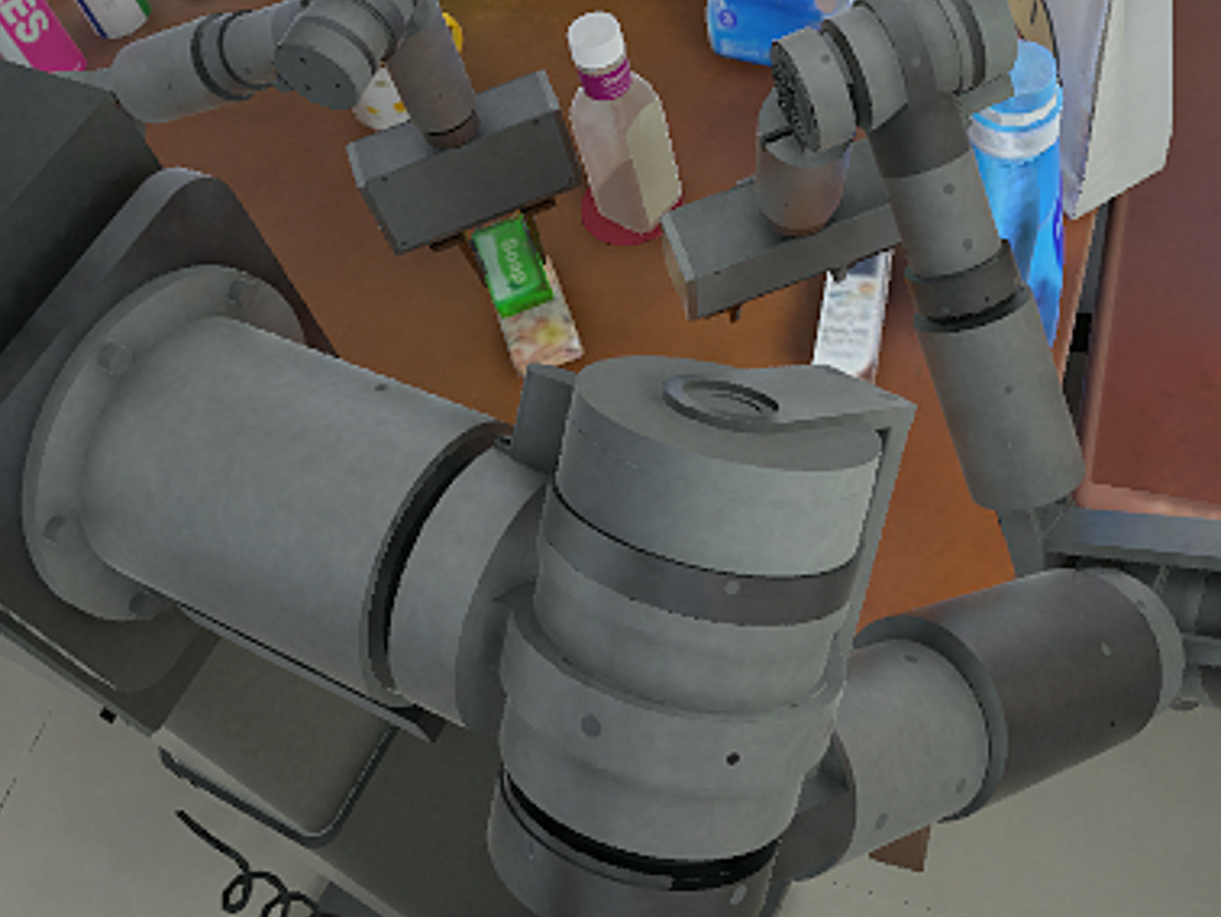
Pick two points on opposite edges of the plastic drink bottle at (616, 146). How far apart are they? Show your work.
True size ≈ 7.4 cm
Edge pixels: (581, 157), (668, 130)
Apparent size = sqrt((668 - 581)^2 + (157 - 130)^2) = 91 px
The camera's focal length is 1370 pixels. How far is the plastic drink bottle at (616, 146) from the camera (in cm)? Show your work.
Depth = focal length * true size / apparent size = 1370 * 7.4 / 91 = 111.4 cm
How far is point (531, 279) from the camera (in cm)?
106.8
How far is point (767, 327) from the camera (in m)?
1.09
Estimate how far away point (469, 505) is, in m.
0.42
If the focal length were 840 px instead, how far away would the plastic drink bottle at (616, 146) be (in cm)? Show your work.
Depth = focal length * true size / apparent size = 840 * 7.4 / 91 = 68.3 cm
